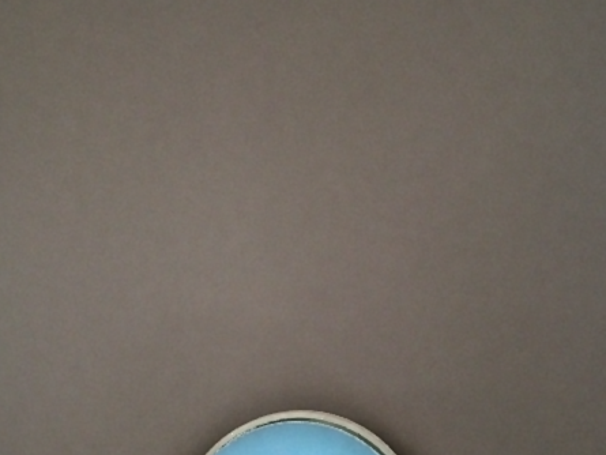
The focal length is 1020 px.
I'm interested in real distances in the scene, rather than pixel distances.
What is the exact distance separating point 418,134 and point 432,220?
25 millimetres

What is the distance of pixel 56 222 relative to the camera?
289 millimetres

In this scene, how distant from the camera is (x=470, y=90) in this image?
289mm

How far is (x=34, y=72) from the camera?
298mm

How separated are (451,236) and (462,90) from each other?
0.137 ft

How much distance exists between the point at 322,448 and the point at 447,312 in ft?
0.191

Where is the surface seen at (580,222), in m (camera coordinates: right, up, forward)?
(0.076, 0.001, 0.280)

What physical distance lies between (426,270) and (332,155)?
42 millimetres

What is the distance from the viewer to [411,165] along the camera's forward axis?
0.286 m

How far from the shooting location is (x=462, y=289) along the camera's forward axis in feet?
0.914

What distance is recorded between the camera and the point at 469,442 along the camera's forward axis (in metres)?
0.271

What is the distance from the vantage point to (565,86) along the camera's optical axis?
288 millimetres

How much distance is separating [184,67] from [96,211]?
4.9 centimetres

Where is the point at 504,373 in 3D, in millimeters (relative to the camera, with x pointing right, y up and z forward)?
(54, -39, 274)

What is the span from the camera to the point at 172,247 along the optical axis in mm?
286

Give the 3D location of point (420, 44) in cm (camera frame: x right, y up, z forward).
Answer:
(3.3, 5.2, 29.2)

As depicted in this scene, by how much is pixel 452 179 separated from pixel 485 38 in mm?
42

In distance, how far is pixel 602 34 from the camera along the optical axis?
0.951ft
